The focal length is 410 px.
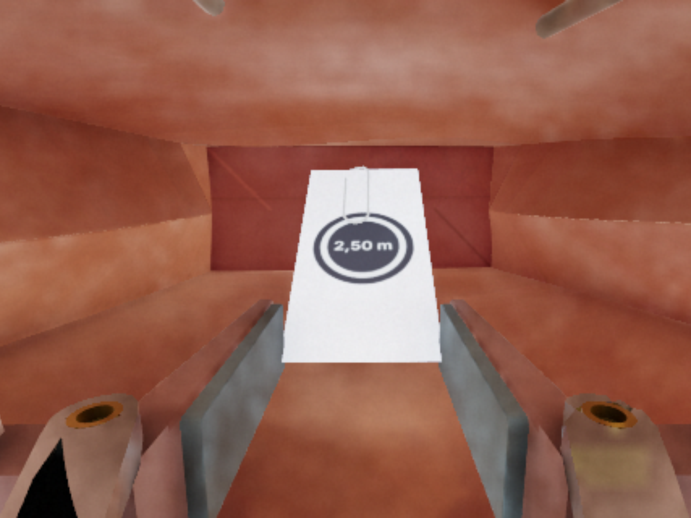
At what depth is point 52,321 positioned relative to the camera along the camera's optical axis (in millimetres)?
165

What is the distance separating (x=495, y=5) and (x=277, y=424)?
0.116 m

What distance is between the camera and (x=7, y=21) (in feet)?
0.267

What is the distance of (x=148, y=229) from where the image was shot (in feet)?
0.608

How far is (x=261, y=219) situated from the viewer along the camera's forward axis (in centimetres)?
35.0

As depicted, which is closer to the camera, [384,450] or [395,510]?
[395,510]

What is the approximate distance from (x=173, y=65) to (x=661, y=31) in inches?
4.87

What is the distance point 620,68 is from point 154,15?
0.113m

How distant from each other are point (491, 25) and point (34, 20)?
86 mm

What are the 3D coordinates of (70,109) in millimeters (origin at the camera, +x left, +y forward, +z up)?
(104, 163, 57)

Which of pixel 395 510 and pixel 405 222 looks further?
pixel 405 222

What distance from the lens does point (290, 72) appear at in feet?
0.450

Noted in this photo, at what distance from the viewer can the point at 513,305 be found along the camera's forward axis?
0.734ft

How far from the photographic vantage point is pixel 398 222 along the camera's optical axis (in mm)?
155

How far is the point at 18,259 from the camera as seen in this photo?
4.39 inches

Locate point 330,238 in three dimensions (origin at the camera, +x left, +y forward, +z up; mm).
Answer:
(5, 151, 7)

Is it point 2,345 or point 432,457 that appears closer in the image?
point 432,457
